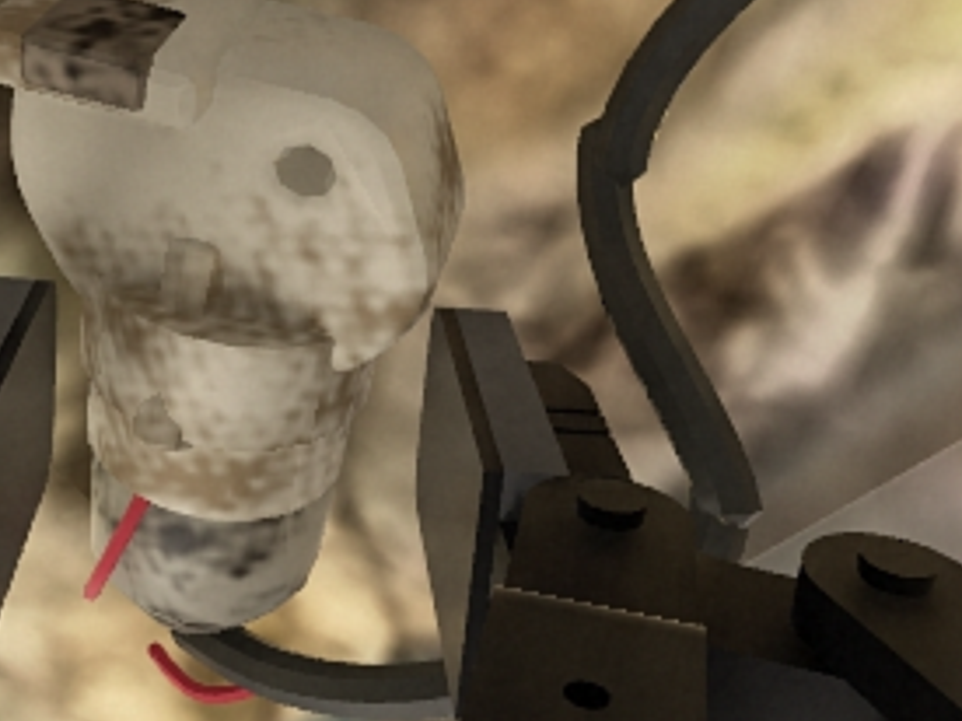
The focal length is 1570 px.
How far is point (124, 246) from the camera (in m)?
0.16
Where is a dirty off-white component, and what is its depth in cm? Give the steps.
Location: (176, 194)
Edges: (59, 266), (458, 148)
Size in pixels = √((458 − 59)² + (266 − 148)²) = 416 px
Physical size ≈ 4.2 cm
Depth = focal length × physical size / size in pixels = 1570 × 4.2 / 416 = 15.9 cm
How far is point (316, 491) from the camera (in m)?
0.17
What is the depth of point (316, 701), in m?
0.17
